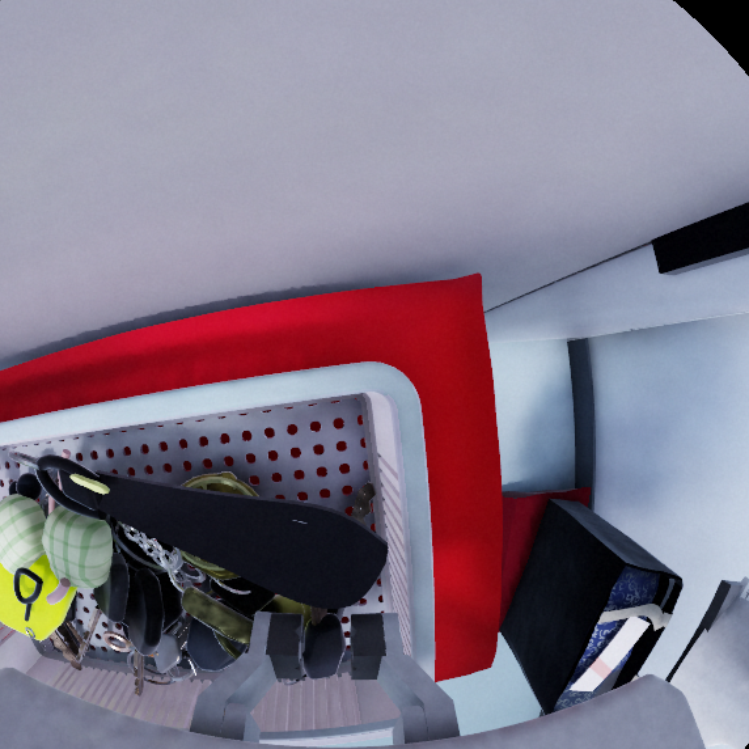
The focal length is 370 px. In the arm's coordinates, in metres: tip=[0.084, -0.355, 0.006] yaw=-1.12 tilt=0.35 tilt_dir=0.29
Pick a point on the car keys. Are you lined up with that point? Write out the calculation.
Car keys: at (138, 605)
Spot straight below the gripper: (325, 597)
Error right in the image ≈ -0.077 m
Error up in the image ≈ -0.012 m
Image right, in the arm's axes = (cos(yaw), sin(yaw)) = (cos(-1.12), sin(-1.12)) = (0.436, -0.900)
Image up, in the arm's axes = (-sin(yaw), cos(yaw)) = (0.900, 0.436)
Move = error right × image right + error up × image up = -0.077 × (0.436, -0.900) + (-0.012) × (0.900, 0.436) = (-0.044, 0.064) m
Target = tip + move = (0.084, -0.355) + (-0.044, 0.064) = (0.040, -0.291) m
Length of the move = √((-0.044)² + 0.064²) = 0.078 m
Lined up (within 0.02 m)? 0.078 ≥ 0.02, so no
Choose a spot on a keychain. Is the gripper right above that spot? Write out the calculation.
Keychain: at (269, 533)
Spot straight below the gripper: (325, 597)
Error right in the image ≈ -0.016 m
Error up in the image ≈ 0.033 m
Image right, in the arm's axes = (cos(yaw), sin(yaw)) = (cos(-1.12), sin(-1.12)) = (0.436, -0.900)
Image up, in the arm's axes = (-sin(yaw), cos(yaw)) = (0.900, 0.436)
Move = error right × image right + error up × image up = -0.016 × (0.436, -0.900) + 0.033 × (0.900, 0.436) = (0.023, 0.029) m
Target = tip + move = (0.084, -0.355) + (0.023, 0.029) = (0.107, -0.326) m
Length of the move = √(0.023² + 0.029²) = 0.037 m
Lined up (within 0.02 m)? 0.037 ≥ 0.02, so no
